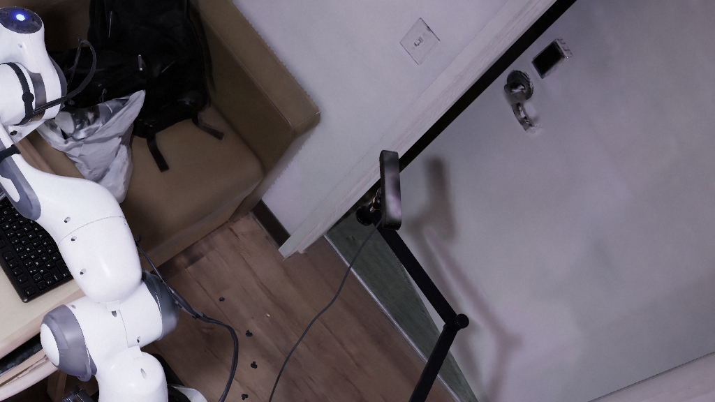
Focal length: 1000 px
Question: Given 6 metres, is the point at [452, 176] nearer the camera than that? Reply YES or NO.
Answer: YES

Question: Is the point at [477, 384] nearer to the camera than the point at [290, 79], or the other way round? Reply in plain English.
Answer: I'd say the point at [290, 79].

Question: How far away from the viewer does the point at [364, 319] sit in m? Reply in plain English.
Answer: Maybe 3.32 metres.

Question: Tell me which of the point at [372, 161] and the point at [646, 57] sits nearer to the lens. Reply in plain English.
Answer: That would be the point at [646, 57].

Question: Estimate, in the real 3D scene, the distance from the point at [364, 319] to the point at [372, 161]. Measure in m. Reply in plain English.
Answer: Roughly 0.80 metres.

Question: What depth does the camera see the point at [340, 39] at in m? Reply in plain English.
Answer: It's 2.55 metres away.

